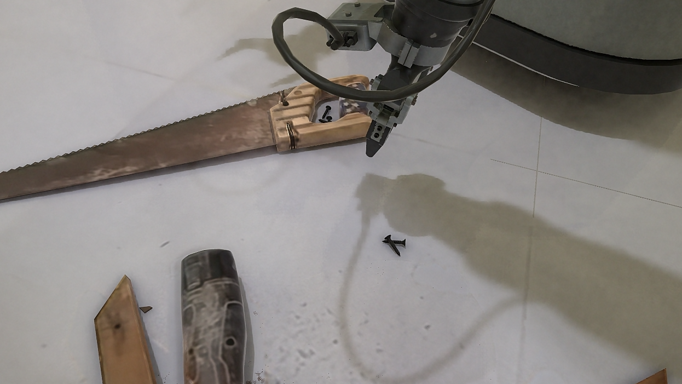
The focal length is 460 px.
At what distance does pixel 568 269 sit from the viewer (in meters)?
0.456

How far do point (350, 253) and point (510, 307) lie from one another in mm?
159

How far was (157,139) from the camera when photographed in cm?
55.5

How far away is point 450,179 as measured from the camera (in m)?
0.539

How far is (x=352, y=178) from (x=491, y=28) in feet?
0.951

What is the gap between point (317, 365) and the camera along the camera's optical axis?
37.9 cm

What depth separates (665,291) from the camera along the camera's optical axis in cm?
44.2

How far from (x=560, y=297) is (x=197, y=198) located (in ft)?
1.259

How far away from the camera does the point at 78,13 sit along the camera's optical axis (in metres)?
0.786

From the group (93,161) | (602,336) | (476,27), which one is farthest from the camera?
(93,161)

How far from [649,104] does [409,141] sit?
0.377 meters

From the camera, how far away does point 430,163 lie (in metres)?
0.557

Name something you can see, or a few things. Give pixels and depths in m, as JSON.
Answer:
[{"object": "hand saw", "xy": [129, 153], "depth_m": 0.536}, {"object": "light brown wood offcut", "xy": [122, 361], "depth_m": 0.345}, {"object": "cordless drill", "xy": [219, 287], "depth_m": 0.372}]

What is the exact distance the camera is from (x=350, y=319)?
0.409m

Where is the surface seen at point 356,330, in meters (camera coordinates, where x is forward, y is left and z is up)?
(0.402, -0.013, -0.121)

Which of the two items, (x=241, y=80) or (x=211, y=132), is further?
(x=241, y=80)

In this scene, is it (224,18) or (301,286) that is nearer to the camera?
(301,286)

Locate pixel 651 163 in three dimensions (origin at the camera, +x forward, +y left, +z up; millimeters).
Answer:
(574, -392, 36)
